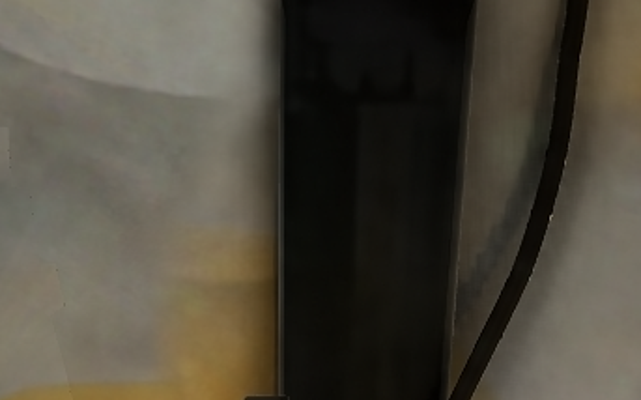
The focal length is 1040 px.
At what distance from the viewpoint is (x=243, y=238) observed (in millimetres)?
286

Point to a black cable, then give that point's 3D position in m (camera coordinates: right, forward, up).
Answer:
(574, 14), at (0.064, 0.269, 0.047)

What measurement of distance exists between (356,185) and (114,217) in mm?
62

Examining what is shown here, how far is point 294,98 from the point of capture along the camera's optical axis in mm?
263

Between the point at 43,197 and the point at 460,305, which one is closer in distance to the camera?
the point at 43,197

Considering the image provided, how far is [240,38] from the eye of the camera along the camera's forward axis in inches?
10.20

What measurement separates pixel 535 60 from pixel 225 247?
97mm

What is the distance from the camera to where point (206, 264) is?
0.284 meters

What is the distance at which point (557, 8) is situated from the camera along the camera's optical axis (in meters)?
0.275

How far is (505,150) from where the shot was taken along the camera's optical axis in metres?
0.288

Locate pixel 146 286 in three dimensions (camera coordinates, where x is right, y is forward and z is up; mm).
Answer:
(-47, 276, -23)

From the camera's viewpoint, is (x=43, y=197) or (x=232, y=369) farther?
(x=232, y=369)

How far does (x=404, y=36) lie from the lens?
0.255 m

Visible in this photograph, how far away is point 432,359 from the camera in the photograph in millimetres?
284

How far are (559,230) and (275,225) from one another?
7.8cm

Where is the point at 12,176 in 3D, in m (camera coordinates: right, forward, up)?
(-0.075, 0.250, 0.006)

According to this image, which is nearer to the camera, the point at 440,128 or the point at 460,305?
the point at 440,128

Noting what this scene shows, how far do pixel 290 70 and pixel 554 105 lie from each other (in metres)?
0.070
